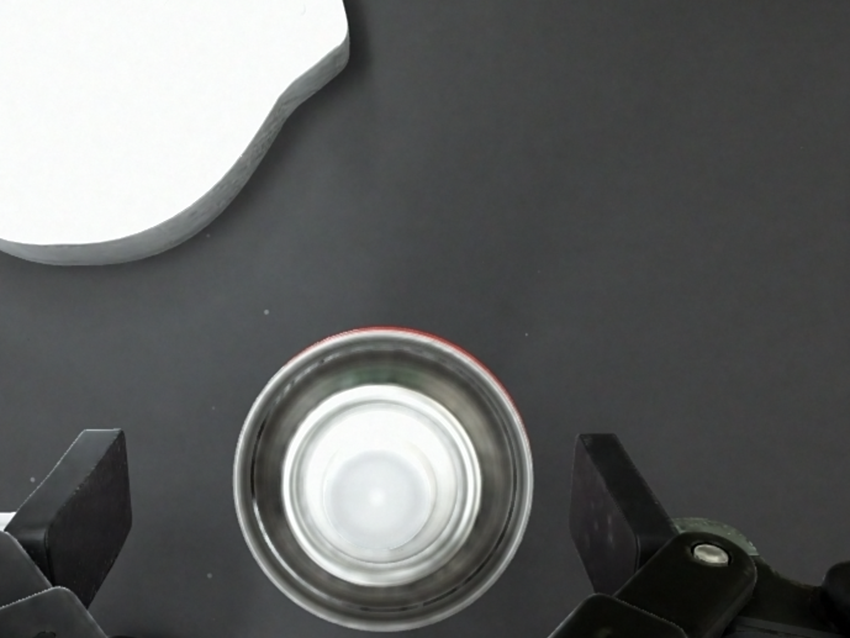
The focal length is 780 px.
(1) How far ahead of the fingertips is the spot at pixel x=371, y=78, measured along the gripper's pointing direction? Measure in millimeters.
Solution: 150 mm
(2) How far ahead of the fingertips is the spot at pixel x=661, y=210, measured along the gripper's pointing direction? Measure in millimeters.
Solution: 127 mm
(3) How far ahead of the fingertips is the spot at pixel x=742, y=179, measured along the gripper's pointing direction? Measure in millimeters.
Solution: 130 mm
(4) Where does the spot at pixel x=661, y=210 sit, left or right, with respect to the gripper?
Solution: Right
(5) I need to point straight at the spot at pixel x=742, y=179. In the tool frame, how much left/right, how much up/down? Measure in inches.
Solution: 5.2 in to the right, 1.4 in up
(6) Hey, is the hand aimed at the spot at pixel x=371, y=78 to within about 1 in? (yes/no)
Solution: No
